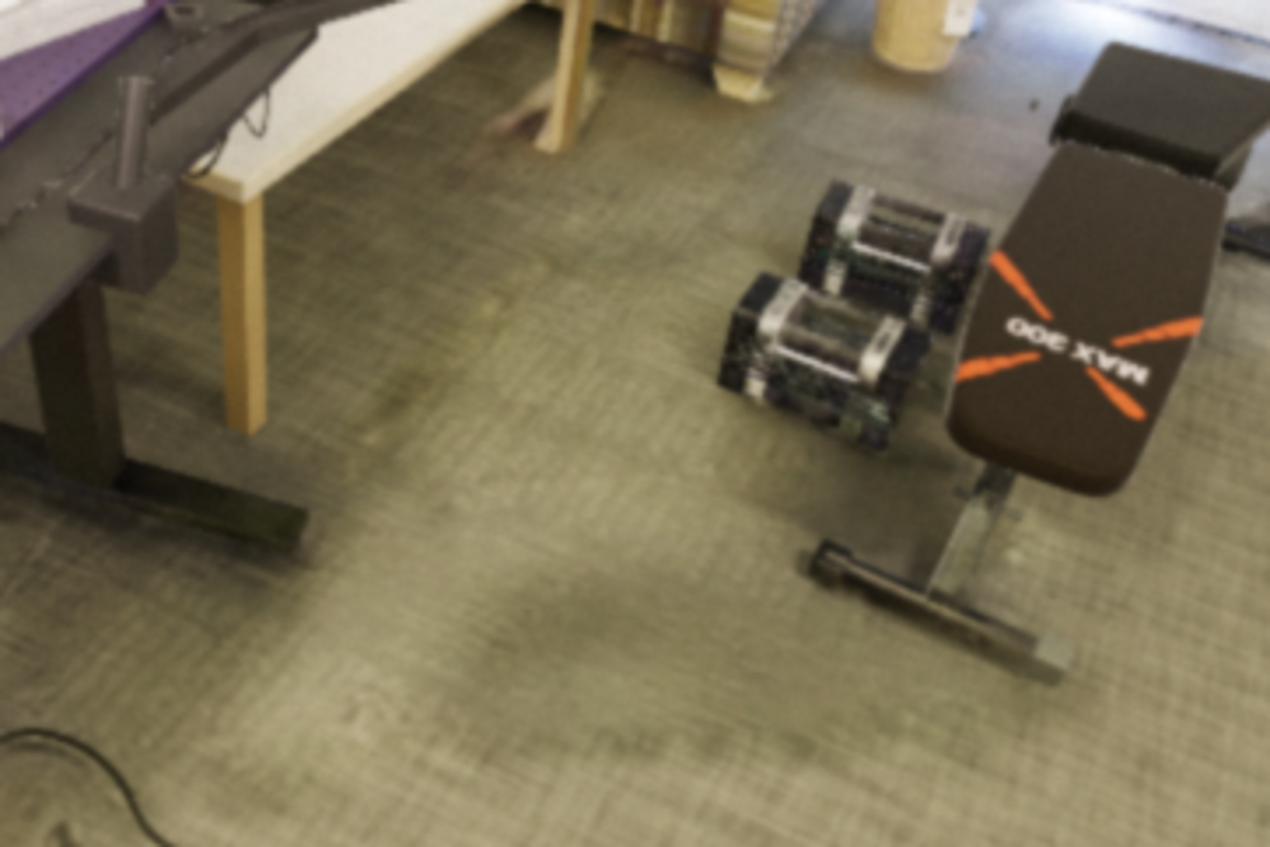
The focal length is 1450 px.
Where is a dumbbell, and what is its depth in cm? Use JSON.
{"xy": [760, 316], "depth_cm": 230.8}
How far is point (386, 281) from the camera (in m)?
2.524
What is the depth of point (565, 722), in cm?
187.5
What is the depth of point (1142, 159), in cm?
239.8
